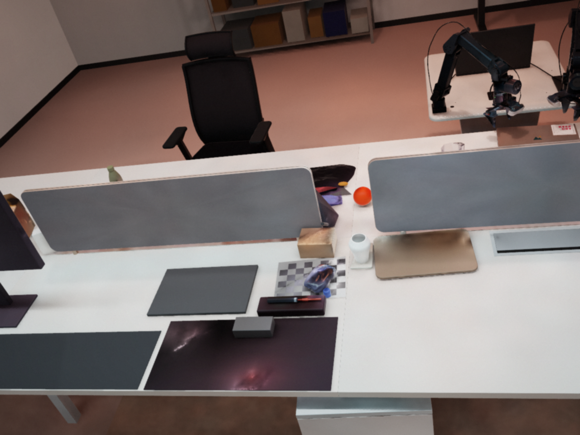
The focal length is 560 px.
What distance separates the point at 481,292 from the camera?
71.96 inches

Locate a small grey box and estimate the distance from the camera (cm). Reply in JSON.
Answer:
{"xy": [246, 325], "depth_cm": 185.8}

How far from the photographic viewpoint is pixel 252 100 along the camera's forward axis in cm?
345.1

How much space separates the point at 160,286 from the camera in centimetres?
214.5

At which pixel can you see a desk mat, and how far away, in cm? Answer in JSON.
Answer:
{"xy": [150, 338], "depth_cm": 194.7}

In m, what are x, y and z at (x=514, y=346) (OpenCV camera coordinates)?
(0.654, 0.376, 1.640)

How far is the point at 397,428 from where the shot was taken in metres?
1.683

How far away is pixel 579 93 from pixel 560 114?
1.742 meters

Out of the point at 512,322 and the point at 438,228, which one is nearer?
the point at 512,322

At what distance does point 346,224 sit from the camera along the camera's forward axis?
7.362ft

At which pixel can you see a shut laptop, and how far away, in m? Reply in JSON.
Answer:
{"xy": [414, 259], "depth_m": 1.986}

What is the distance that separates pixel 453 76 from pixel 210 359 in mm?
2102

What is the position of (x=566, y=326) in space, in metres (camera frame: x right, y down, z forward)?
(0.815, 0.323, 1.659)

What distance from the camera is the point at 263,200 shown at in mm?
2113

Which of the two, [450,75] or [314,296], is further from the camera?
[450,75]

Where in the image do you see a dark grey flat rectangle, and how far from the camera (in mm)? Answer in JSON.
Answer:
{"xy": [199, 282], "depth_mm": 2115}

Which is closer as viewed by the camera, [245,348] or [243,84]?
[245,348]

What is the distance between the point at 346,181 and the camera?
8.137 feet

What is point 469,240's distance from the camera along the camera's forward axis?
2.013m

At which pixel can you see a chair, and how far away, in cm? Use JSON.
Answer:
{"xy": [229, 121], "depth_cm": 358.0}

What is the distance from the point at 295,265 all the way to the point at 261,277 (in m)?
0.132

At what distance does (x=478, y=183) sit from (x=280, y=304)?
0.800m
